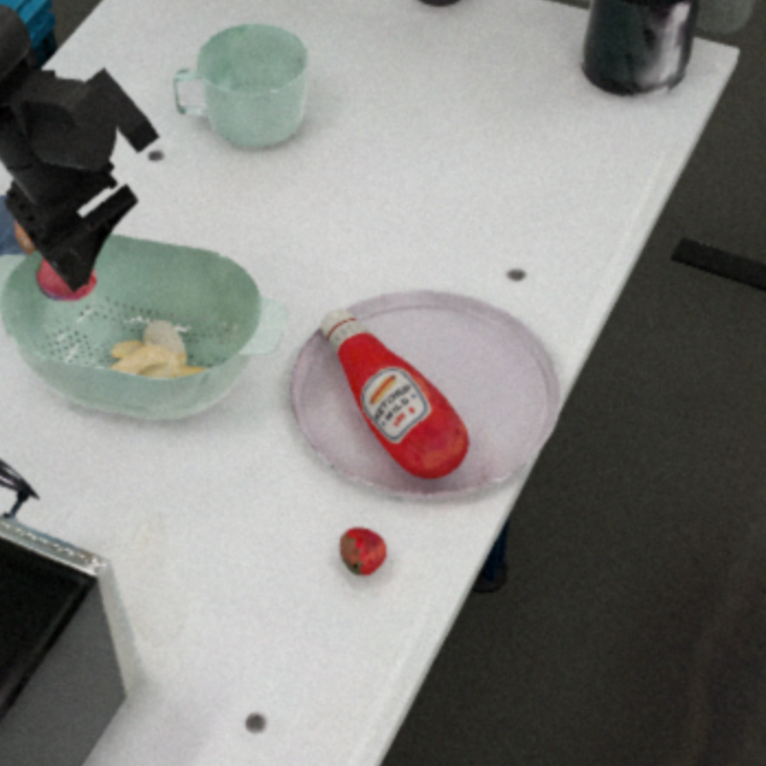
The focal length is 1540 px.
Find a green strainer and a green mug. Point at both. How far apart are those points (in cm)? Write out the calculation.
Green strainer: at (178, 290), depth: about 160.2 cm
Green mug: at (249, 73), depth: about 183.4 cm
Difference across the image: about 30.0 cm
Depth difference = 183.4 - 160.2 = 23.2 cm
Straight-line distance = sqrt(difference across the image^2 + depth difference^2) = sqrt(30.0^2 + 23.2^2) = 37.9 cm
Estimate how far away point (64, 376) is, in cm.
149.0
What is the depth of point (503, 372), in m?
1.566
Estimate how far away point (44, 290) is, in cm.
146.9
